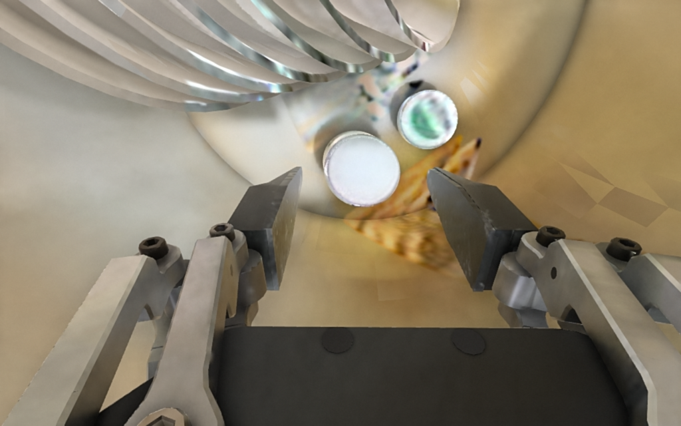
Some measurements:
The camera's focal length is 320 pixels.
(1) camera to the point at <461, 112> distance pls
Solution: Approximately 0.178 metres
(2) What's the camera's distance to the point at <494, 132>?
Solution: Approximately 0.180 metres
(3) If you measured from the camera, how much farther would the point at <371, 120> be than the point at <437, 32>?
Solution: Approximately 0.053 metres
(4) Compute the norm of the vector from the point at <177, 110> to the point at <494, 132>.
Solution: Approximately 0.161 metres
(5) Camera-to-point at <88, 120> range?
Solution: Approximately 0.131 metres
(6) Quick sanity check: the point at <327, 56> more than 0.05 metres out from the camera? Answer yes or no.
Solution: Yes
